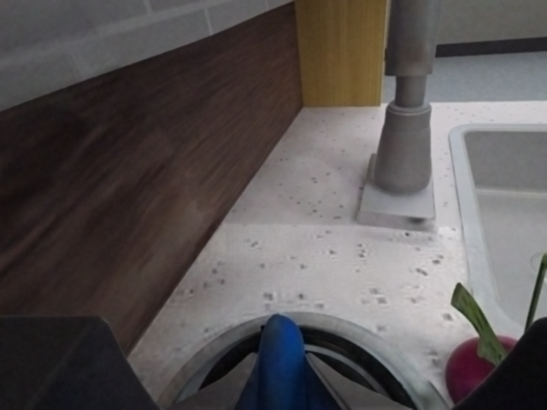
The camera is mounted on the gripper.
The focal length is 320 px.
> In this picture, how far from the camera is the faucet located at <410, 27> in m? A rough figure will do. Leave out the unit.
0.12
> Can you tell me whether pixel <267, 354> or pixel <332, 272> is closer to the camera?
pixel <267, 354>
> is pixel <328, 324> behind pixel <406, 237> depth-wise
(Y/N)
N.
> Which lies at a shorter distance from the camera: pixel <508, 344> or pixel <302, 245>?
pixel <508, 344>
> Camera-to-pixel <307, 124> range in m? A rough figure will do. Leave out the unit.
0.40
